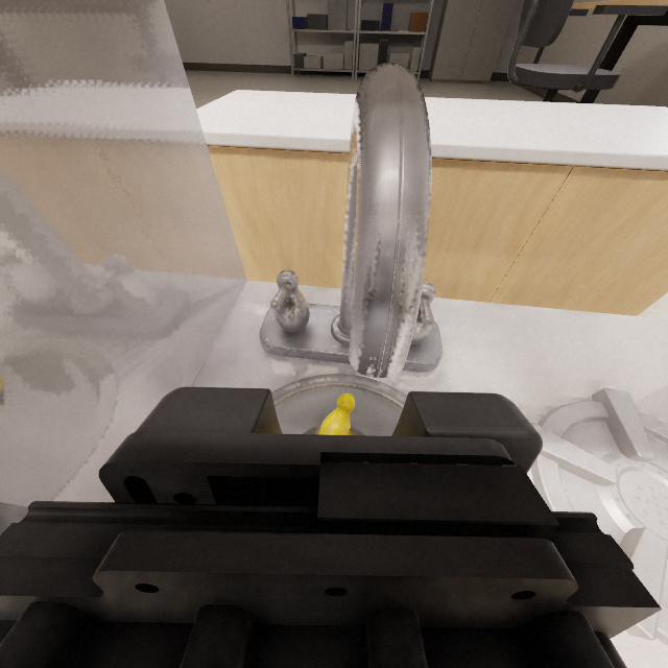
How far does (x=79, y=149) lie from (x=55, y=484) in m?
0.14

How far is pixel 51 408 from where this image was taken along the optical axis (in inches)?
4.25

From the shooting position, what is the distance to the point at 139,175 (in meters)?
0.14

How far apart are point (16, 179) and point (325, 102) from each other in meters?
0.94

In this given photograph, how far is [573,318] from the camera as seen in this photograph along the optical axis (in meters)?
0.25

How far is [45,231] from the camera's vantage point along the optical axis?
3.91 inches

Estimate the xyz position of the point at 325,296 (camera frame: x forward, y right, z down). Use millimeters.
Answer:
(268, -9, -37)

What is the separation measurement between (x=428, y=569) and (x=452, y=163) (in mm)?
711

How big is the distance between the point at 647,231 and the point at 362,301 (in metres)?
0.94

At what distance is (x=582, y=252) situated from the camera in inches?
26.72

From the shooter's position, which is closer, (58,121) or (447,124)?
(58,121)

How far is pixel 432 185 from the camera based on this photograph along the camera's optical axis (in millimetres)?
606

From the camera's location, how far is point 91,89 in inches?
4.33

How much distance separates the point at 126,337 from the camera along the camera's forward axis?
140mm

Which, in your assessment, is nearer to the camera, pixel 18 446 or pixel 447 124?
pixel 18 446

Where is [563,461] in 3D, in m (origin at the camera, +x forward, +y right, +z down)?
(0.162, 0.140, 0.078)

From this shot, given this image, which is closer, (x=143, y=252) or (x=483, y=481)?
(x=483, y=481)
